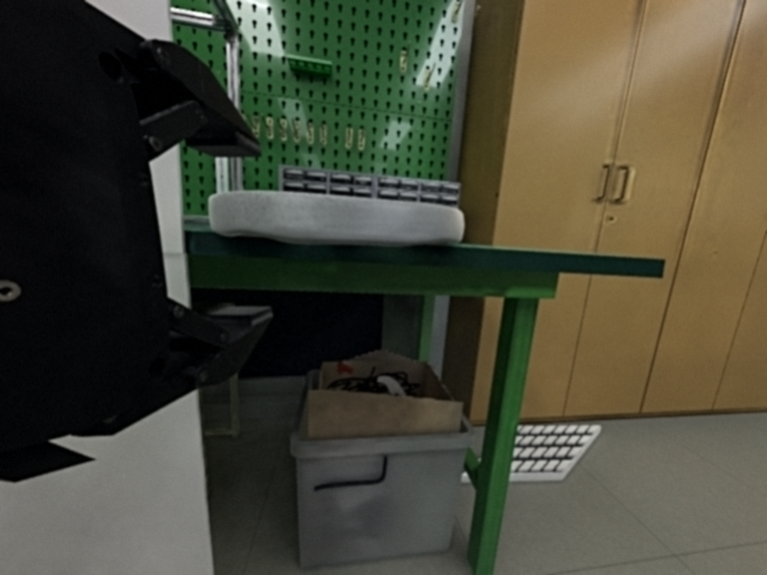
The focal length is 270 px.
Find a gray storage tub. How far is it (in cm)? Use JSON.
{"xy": [347, 500], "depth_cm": 66.9}
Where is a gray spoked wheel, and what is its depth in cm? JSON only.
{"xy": [306, 228], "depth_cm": 20.6}
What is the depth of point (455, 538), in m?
0.790
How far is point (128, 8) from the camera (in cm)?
24.1
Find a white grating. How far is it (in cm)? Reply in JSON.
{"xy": [537, 445], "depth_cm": 114.3}
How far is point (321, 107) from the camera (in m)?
1.047
